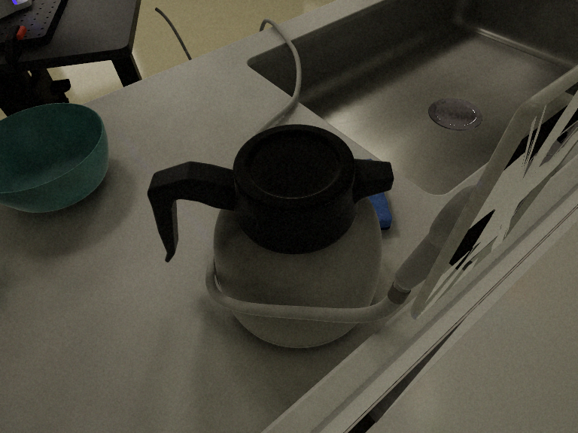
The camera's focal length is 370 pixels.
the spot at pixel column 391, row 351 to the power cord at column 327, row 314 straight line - 1.8 inches
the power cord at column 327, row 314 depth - 9.2 inches
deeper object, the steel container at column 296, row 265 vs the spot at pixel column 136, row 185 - the spot at pixel column 136, row 185
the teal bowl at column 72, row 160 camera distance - 21.2 inches
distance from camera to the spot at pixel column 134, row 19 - 30.8 inches
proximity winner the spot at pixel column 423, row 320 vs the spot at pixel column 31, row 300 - the spot at pixel column 423, row 320
